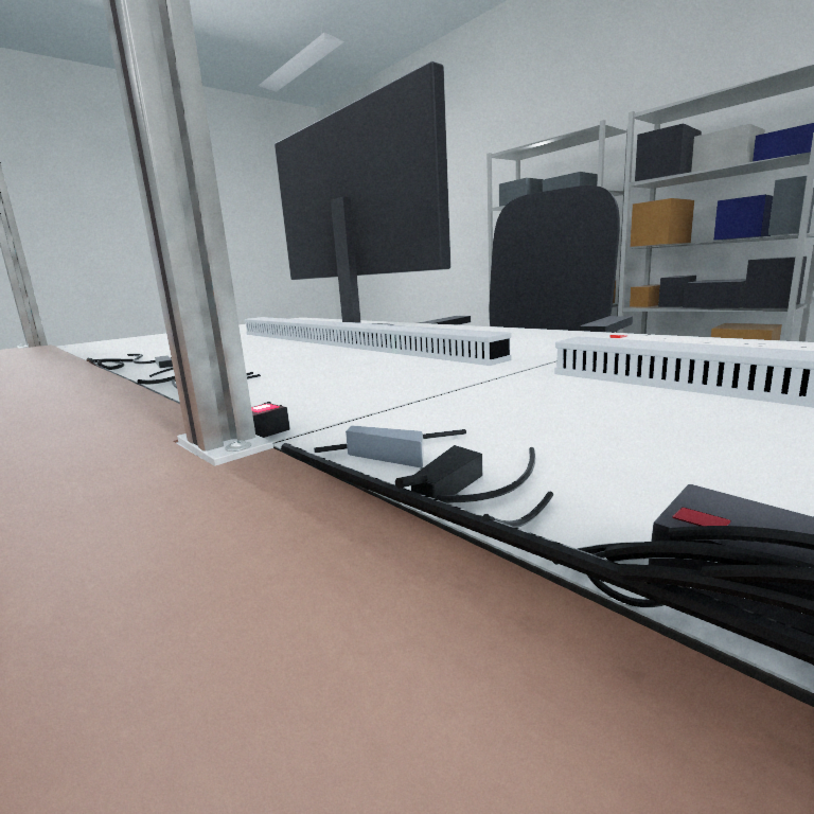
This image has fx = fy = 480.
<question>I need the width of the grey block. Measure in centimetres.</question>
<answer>approximately 2.4 cm</answer>
